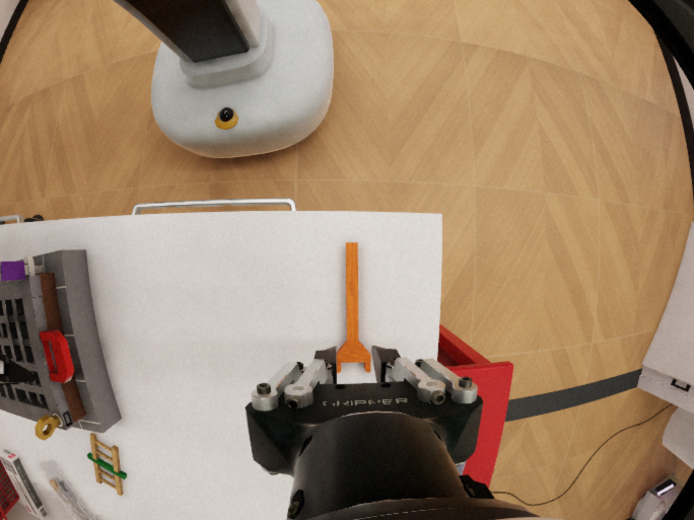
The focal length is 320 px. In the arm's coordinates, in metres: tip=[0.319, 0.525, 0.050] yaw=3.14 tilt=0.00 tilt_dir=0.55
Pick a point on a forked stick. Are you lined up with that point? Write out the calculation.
Forked stick: pixel (358, 354)
Going straight down, the gripper lands at: (352, 333)
Offset right in the picture ≈ 0.005 m
Offset up in the picture ≈ -0.019 m
Picture right, in the arm's axes = (cos(yaw), sin(yaw)) = (cos(3.14), sin(3.14)) = (-1.000, 0.002)
Picture up, in the arm's axes = (-sin(yaw), cos(yaw)) = (-0.002, -1.000)
Move = offset right × picture right + offset up × picture up = 0.005 × (-1.000, 0.002) + (-0.019) × (-0.002, -1.000) = (-0.005, 0.019) m
New position = tip + move = (0.319, 0.525) + (-0.005, 0.019) = (0.314, 0.544) m
Distance to move = √((-0.005)² + 0.019²) = 0.01965 m
Lined up (within 0.02 m)? 0.01965 < 0.02, so yes
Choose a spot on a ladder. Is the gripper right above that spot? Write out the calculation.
Ladder: pixel (116, 457)
Going straight down, the gripper lands at: (352, 333)
Offset right in the picture ≈ -0.288 m
Offset up in the picture ≈ -0.175 m
Picture right, in the arm's axes = (cos(yaw), sin(yaw)) = (cos(3.14), sin(3.14)) = (-1.000, 0.002)
Picture up, in the arm's axes = (-sin(yaw), cos(yaw)) = (-0.002, -1.000)
Move = offset right × picture right + offset up × picture up = -0.288 × (-1.000, 0.002) + (-0.175) × (-0.002, -1.000) = (0.288, 0.174) m
New position = tip + move = (0.319, 0.525) + (0.288, 0.174) = (0.607, 0.699) m
Distance to move = √(0.288² + 0.174²) = 0.336 m
Lined up (within 0.02 m)? 0.336 ≥ 0.02, so no
